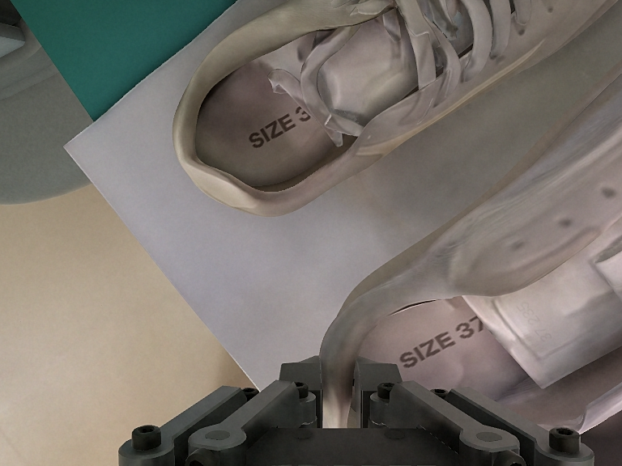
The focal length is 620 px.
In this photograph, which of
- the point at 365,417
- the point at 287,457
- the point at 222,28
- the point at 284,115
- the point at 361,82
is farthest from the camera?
the point at 222,28

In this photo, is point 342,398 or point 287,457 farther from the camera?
point 342,398

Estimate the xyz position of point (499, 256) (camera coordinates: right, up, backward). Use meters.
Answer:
(0.054, -0.007, -0.179)

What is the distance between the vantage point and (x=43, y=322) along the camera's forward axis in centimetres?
123.8

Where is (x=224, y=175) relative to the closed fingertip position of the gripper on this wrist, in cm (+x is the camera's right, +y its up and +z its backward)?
(-4.5, 7.3, -3.2)

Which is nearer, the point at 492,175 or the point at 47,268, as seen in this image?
the point at 492,175

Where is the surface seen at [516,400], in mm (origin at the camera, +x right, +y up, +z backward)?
(78, -64, -237)

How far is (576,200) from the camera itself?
0.586 ft

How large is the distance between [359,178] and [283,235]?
5.3cm

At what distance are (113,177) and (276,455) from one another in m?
0.263

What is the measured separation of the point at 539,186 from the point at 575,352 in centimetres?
6.5

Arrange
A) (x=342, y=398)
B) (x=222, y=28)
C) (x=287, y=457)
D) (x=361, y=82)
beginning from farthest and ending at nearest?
(x=222, y=28), (x=361, y=82), (x=342, y=398), (x=287, y=457)

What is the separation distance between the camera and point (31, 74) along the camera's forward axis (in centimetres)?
82.6

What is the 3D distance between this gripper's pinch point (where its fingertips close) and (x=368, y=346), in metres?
0.021

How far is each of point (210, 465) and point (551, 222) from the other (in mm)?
118

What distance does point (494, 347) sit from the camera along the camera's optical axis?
23.9cm

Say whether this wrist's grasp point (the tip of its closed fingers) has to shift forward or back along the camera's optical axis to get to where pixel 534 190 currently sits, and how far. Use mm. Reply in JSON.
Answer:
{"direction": "back", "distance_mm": 44}

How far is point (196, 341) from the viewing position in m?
1.206

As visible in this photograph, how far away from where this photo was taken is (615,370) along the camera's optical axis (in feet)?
0.725

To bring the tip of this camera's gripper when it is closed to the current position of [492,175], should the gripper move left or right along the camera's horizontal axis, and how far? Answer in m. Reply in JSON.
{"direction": "right", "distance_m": 0.086}

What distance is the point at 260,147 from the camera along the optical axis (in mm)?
308

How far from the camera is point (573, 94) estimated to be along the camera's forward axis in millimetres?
312

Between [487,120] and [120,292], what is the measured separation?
3.304ft

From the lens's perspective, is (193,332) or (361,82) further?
(193,332)

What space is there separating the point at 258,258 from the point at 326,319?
0.173 feet

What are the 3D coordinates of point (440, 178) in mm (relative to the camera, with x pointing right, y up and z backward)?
(69, 29, -331)

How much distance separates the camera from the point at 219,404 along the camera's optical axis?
0.137 meters
